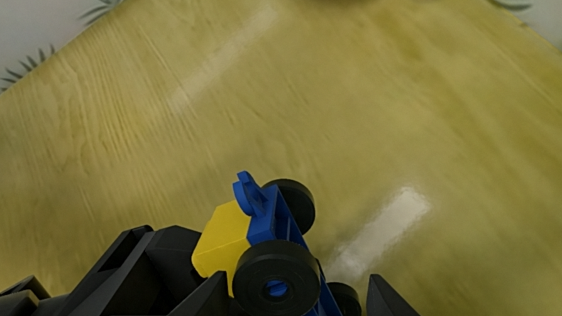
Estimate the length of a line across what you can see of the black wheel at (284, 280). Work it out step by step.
Physical size ≈ 2.6 cm
Endpoints: (232, 280), (319, 280)
Size in pixels = 319 − 232 = 87 px
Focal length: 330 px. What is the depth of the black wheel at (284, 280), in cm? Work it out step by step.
Depth = focal length × physical size ÷ size in pixels = 330 × 2.6 ÷ 87 = 9.9 cm
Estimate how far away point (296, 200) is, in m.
0.142
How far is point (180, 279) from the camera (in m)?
0.156
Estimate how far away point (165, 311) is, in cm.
18.6
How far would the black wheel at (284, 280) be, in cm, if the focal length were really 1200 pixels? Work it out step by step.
Depth = focal length × physical size ÷ size in pixels = 1200 × 2.6 ÷ 87 = 35.9 cm
